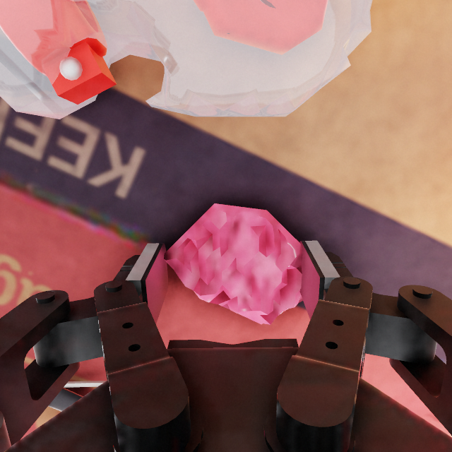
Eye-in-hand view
(1) Looking at the picture, what's the actual width of the pink scrap?
Solution: About 0.054 meters
(2) Which is nearest the camera out of the red bicycle component near x=88, y=69 and the pink scrap?
Solution: The red bicycle component
